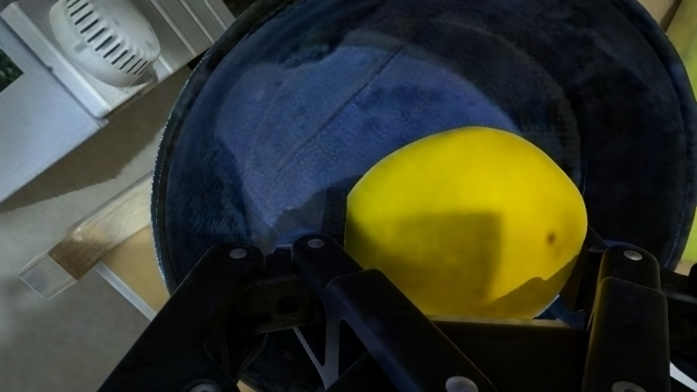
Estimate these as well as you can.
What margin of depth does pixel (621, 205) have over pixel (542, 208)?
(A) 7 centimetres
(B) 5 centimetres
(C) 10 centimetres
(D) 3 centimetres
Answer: A
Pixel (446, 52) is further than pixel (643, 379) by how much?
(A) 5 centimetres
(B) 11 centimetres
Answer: B
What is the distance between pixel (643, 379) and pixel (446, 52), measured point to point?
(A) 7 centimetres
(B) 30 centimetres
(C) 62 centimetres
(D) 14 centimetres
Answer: D
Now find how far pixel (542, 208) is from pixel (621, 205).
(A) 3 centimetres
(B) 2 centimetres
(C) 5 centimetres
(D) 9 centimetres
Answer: D
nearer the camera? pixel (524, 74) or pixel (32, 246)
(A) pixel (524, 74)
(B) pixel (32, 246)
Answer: A
